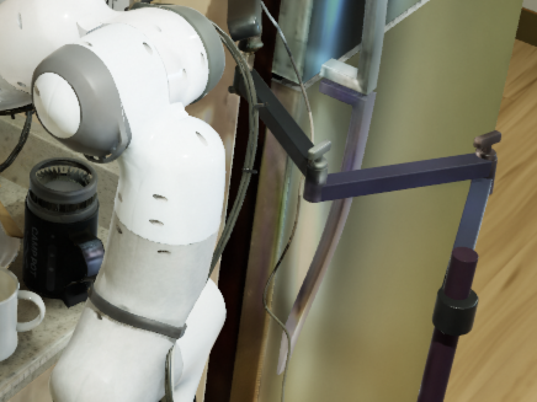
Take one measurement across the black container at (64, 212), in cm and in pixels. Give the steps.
Real span ≈ 19.8 cm
Edges: (61, 299), (67, 157)
Span in the image = sqrt((67 - 61)^2 + (299 - 157)^2) = 142 px
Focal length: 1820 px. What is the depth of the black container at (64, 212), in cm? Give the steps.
Distance = focal length * real span / span in the image = 1820 * 19.8 / 142 = 253.8 cm
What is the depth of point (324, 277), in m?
2.769
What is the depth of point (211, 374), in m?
2.788
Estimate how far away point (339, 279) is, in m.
2.824
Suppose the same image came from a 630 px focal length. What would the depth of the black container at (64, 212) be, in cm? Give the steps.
Distance = focal length * real span / span in the image = 630 * 19.8 / 142 = 87.8 cm
